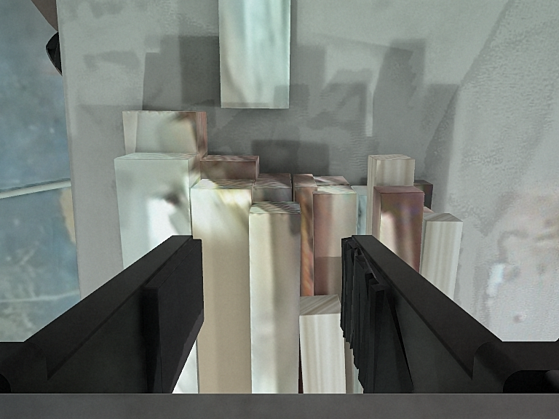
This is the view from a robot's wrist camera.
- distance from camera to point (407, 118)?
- 24.3 centimetres
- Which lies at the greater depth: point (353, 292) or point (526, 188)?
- point (526, 188)
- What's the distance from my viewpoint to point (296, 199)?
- 21.1 centimetres
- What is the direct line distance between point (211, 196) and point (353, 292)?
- 10.9 centimetres
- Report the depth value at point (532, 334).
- 27.7 centimetres
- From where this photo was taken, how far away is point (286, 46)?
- 21.4 centimetres
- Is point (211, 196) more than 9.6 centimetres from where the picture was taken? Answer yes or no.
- yes
